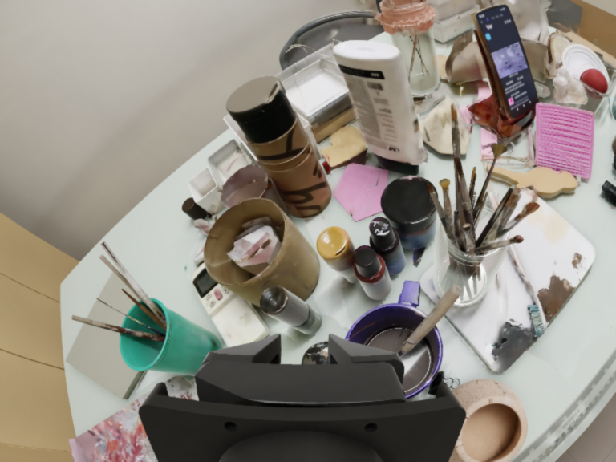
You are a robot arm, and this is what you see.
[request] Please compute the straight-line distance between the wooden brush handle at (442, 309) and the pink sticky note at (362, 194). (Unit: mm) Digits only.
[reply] 249
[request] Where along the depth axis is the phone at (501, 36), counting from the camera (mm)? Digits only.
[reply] 297
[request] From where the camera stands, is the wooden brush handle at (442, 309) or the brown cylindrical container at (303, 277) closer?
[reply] wooden brush handle
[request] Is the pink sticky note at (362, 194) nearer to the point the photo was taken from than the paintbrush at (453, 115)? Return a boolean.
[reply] false
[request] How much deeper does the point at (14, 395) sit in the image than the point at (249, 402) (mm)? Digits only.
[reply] 567
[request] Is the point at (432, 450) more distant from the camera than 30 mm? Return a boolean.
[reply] true
